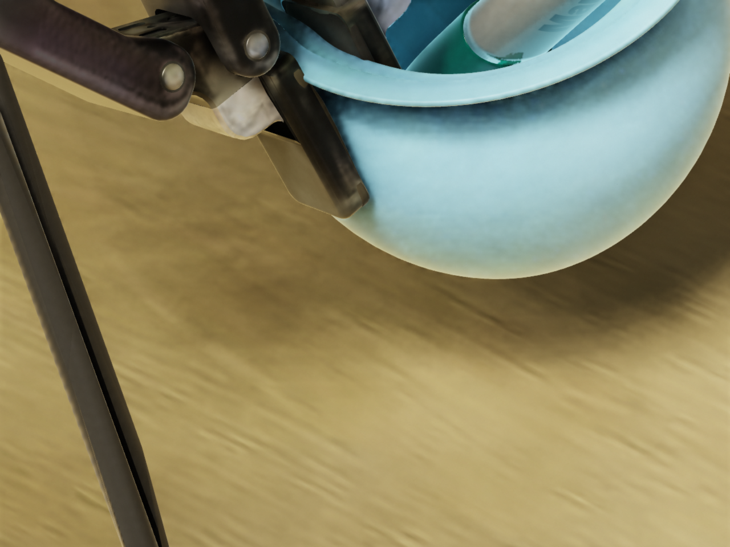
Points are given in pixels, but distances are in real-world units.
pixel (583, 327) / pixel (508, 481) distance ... 46 mm.
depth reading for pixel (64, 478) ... 606 mm.
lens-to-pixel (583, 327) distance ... 612 mm.
